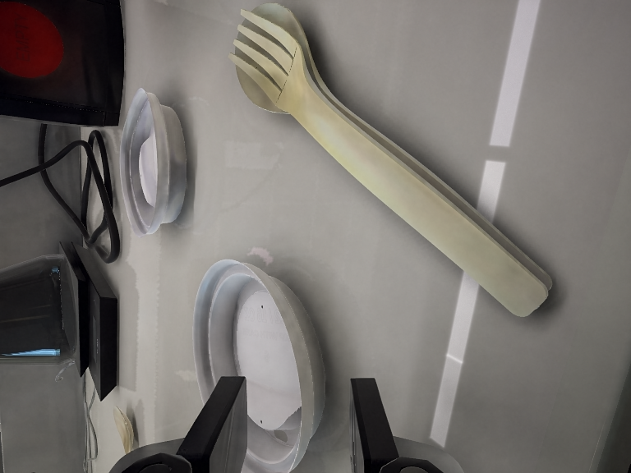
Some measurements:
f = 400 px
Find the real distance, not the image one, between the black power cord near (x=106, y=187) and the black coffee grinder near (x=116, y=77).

0.11 m.

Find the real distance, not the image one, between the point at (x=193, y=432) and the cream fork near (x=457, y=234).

0.07 m.

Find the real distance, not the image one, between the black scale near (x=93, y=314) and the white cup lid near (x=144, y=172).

0.22 m.

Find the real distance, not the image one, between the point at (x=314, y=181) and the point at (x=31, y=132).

0.48 m.

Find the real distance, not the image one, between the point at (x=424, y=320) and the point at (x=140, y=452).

0.08 m.

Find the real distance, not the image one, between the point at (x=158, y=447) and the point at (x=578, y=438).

0.09 m.

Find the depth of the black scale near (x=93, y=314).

0.42 m.

